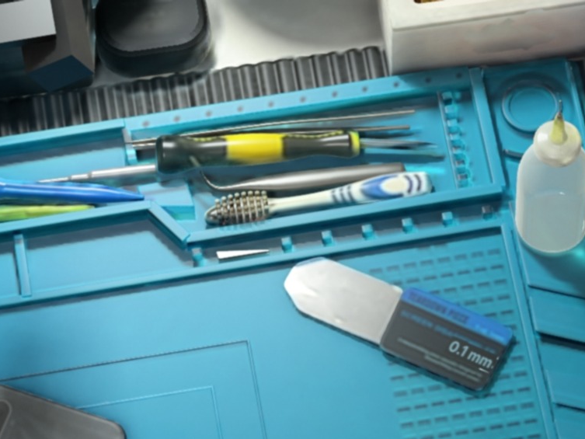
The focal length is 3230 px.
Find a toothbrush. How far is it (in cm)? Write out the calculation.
Location: (345, 197)
Endpoints: (204, 213), (431, 178)
Size in pixels = sqrt((431 - 204)^2 + (213 - 178)^2) = 230 px
Real size: about 11.2 cm
Distance from the camera = focal length * real size / size in pixels = 3230 * 11.2 / 230 = 157.3 cm
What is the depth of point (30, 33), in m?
1.456
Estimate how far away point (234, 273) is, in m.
1.571
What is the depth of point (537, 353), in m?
1.549
